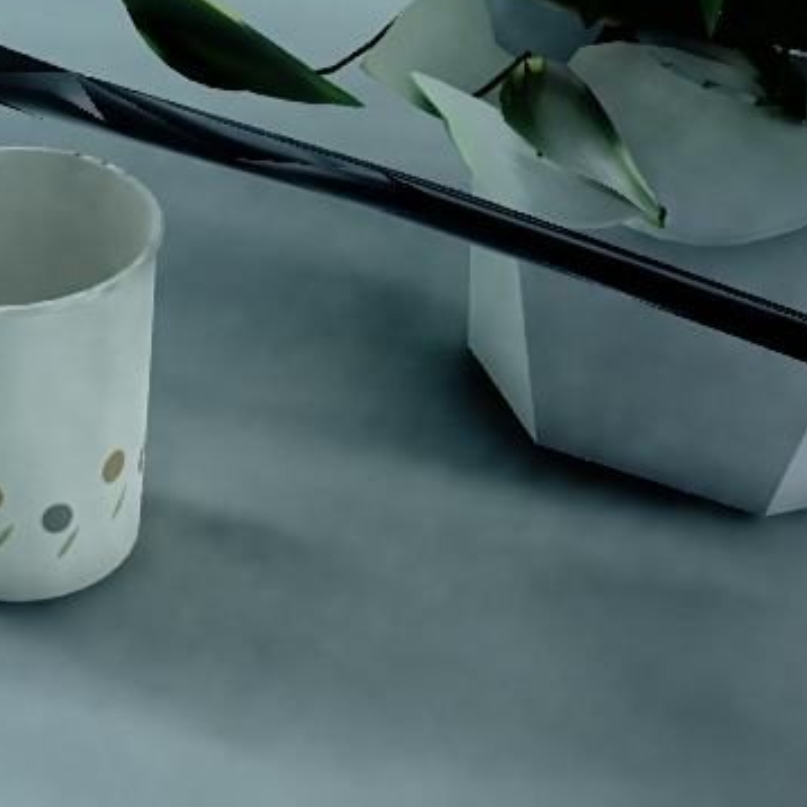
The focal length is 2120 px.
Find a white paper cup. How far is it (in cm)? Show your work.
Pixel: (46, 489)
Opposite edges: (5, 146), (5, 601)
Size in pixels = 601 − 146 = 455 px
True size ≈ 10.3 cm
Depth = focal length × true size / size in pixels = 2120 × 10.3 / 455 = 48.0 cm
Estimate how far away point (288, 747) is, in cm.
44.5
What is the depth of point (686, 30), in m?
0.43
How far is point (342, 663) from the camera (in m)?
0.47
